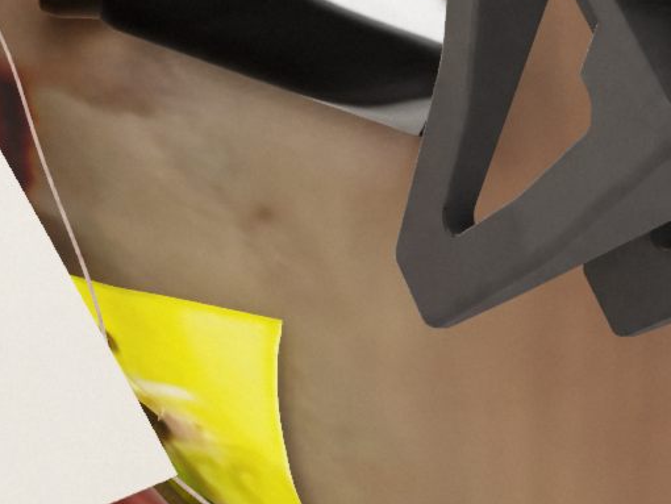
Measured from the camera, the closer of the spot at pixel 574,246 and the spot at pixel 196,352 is the spot at pixel 574,246.
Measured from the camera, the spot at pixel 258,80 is 51.5 cm away.
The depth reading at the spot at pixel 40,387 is 40.6 cm.
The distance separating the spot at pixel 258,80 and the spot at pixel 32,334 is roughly 11.9 cm.
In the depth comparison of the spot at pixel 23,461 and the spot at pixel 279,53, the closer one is the spot at pixel 23,461.
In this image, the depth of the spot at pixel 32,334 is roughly 40.7 cm.
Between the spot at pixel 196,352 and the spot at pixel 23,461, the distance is 8.5 cm.
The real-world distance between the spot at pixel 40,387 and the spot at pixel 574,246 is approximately 8.0 cm.
